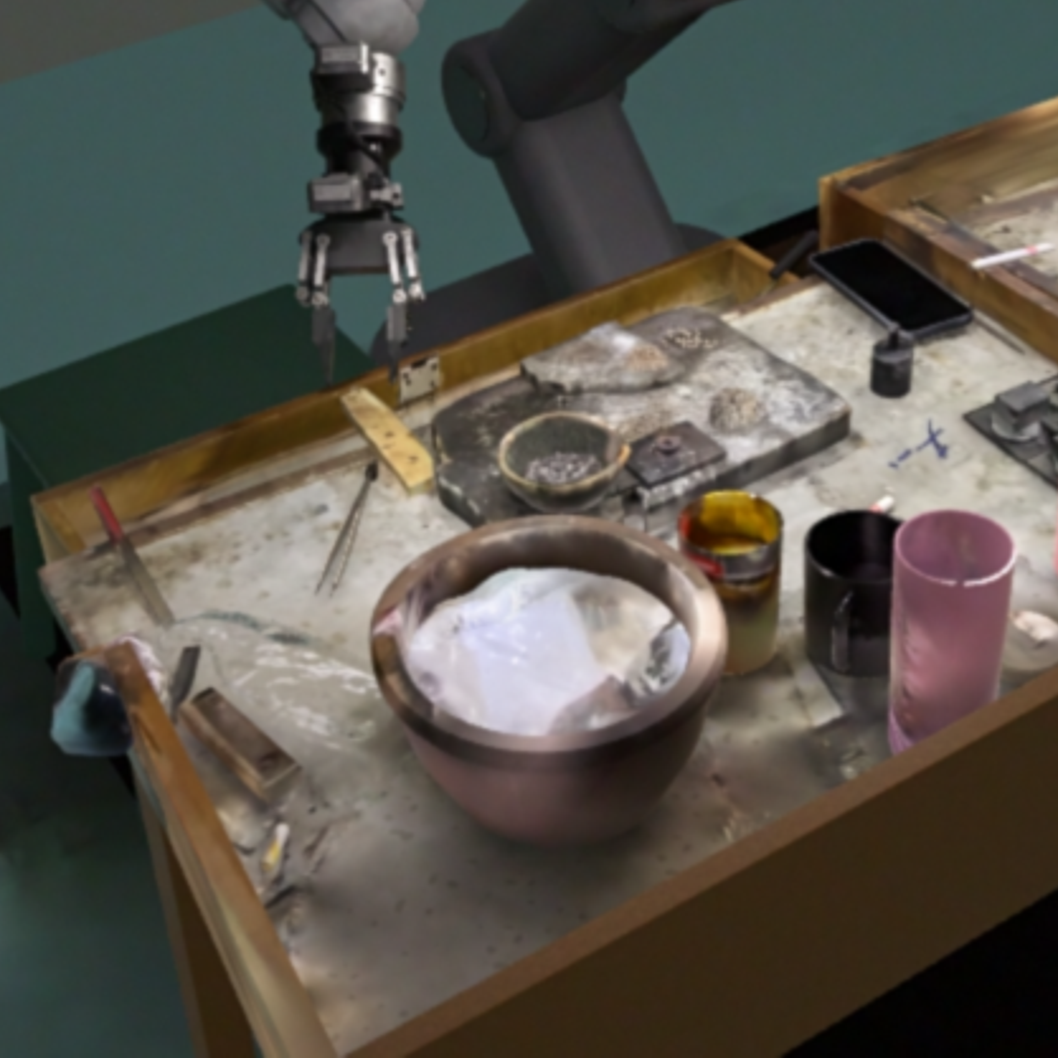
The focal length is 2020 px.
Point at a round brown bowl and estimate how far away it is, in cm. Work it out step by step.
Pixel: (468, 640)
Edges: (437, 545), (673, 781)
Apparent size = sqrt((673 - 437)^2 + (781 - 545)^2) = 334 px
Actual size ≈ 22.9 cm
Distance = focal length * actual size / apparent size = 2020 * 22.9 / 334 = 138.5 cm
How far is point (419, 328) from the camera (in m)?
2.640
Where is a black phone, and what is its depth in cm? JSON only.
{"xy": [914, 310], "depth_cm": 174.4}
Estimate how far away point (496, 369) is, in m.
1.913
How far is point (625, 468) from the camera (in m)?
1.565
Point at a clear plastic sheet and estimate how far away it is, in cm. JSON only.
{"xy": [348, 691], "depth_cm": 141.2}
